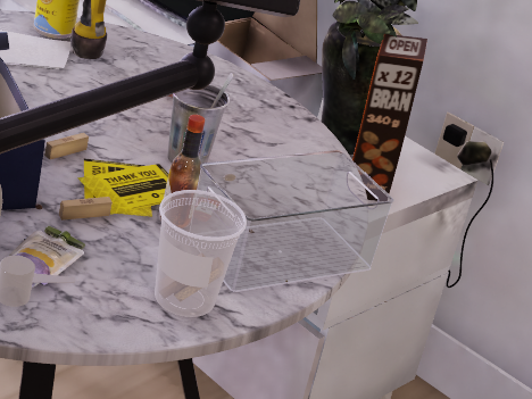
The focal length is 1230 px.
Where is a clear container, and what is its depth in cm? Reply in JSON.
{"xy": [322, 232], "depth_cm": 175.3}
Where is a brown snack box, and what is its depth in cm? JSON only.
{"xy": [388, 142], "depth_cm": 227.4}
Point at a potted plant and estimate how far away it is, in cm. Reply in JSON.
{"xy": [352, 48], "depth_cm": 230.3}
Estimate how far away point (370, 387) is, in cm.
253.7
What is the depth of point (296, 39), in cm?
255.7
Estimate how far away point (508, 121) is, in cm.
259.7
